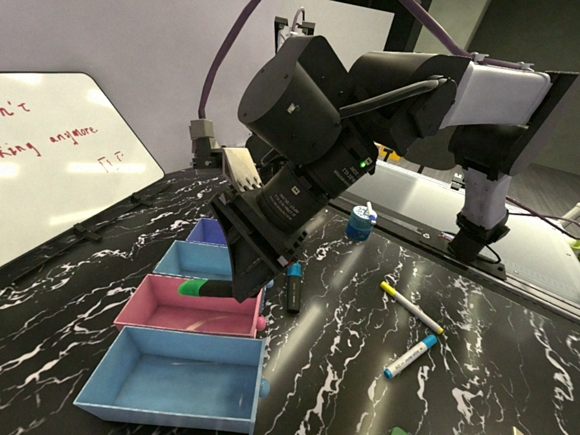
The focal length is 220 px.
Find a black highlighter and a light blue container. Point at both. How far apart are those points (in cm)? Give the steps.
Black highlighter: at (295, 296), depth ≈ 39.4 cm
Light blue container: at (124, 387), depth ≈ 26.9 cm
Gap across the image ≈ 22.4 cm
Depth gap = 39.4 − 26.9 = 12.5 cm
Distance = √(gap across the image² + depth gap²) = √(22.4² + 12.5²) = 25.7 cm
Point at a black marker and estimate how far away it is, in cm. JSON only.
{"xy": [225, 290], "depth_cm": 26.2}
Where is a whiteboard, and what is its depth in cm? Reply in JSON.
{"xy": [88, 154], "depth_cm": 49.9}
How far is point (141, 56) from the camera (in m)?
0.62
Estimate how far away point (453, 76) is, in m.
0.17
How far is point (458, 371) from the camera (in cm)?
34.3
